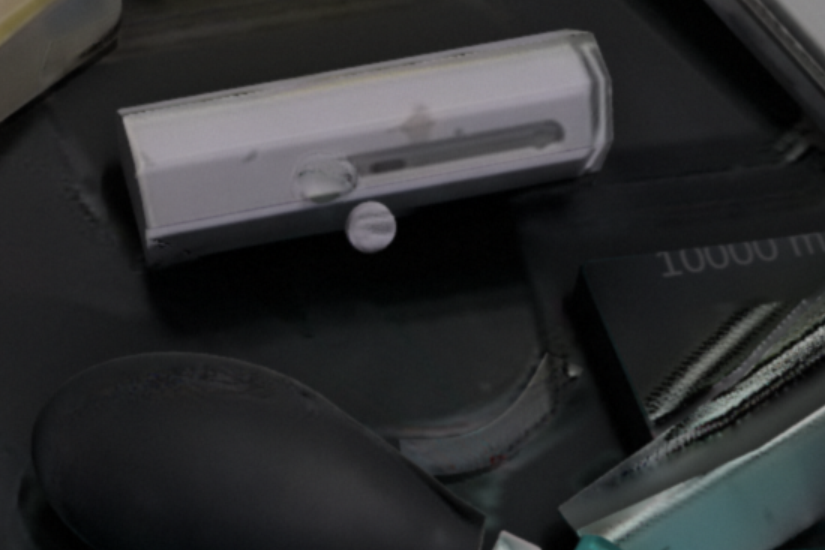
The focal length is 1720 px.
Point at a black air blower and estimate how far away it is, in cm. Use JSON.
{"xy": [218, 477], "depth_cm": 29.4}
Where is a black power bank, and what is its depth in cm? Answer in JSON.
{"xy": [647, 343], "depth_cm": 33.3}
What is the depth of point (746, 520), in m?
0.31
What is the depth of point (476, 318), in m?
0.35
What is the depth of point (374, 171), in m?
0.35
